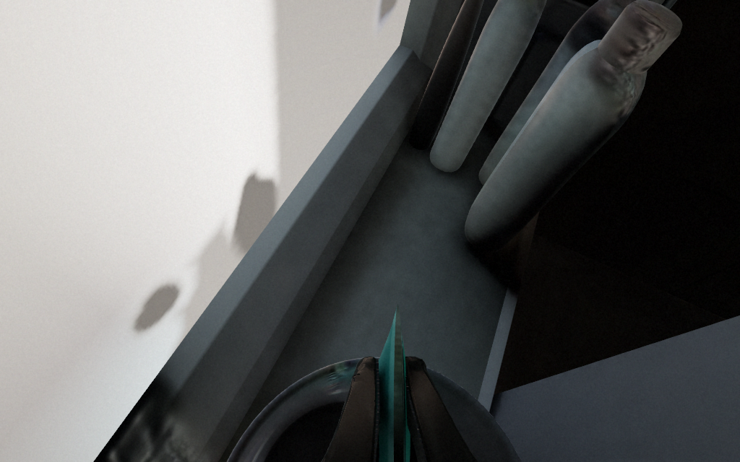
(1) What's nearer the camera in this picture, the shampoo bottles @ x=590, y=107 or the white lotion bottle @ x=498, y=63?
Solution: shampoo bottles
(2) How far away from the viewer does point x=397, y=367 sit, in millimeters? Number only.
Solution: 87
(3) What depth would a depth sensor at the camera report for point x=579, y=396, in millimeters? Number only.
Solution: 205
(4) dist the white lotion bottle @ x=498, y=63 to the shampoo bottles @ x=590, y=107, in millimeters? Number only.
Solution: 93
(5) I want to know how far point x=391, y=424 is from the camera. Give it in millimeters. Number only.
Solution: 83
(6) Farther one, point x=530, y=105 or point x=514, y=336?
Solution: point x=514, y=336
